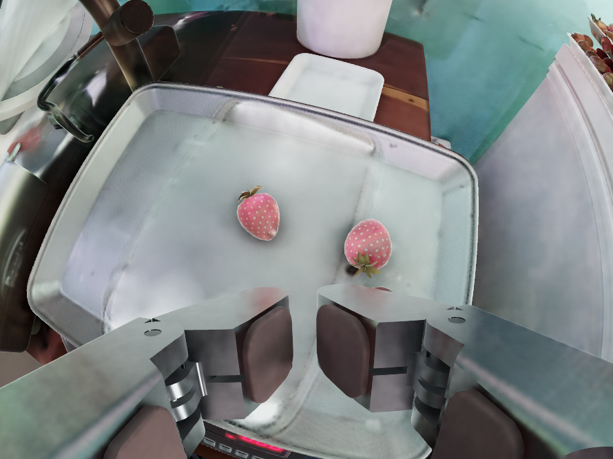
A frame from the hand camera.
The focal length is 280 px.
The real width of the pink strawberry at pixel column 370, row 241 is roughly 3.0 cm.
The distance between the lens and the pink strawberry at pixel column 370, row 241 is 16.3 cm.
